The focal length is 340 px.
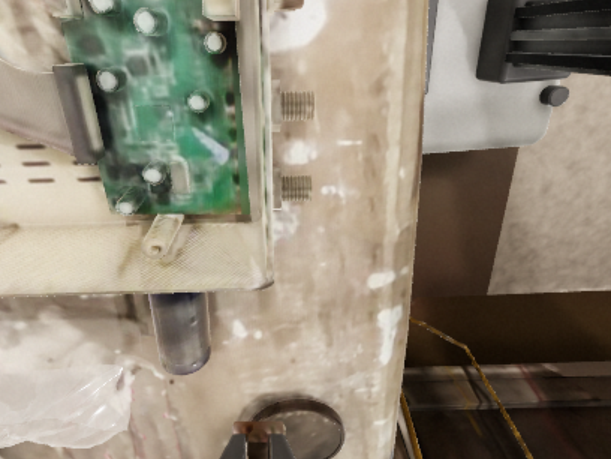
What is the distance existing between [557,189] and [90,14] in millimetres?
1276

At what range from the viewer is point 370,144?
0.424 ft

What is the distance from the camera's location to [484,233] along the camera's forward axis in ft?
3.738

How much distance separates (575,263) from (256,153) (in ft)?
4.672

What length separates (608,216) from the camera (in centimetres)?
116.1

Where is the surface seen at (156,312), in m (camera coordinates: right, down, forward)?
(-0.058, 0.031, 0.130)

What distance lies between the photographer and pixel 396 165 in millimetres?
135

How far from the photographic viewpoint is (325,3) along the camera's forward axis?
0.104 meters

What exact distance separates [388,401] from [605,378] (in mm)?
567

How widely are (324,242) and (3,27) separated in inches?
5.24

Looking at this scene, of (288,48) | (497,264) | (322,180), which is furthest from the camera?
(497,264)

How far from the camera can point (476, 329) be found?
1.111 metres

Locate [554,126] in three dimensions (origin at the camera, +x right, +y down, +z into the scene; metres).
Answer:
(0.657, -0.287, 0.991)

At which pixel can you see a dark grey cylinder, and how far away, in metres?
[180, 317], 0.130 metres

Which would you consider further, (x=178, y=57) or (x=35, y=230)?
(x=35, y=230)

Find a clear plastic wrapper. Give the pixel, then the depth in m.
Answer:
(93,398), 0.161 m

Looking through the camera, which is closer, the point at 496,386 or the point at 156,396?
the point at 156,396

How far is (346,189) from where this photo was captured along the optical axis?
0.137m

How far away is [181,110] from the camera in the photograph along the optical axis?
0.100m
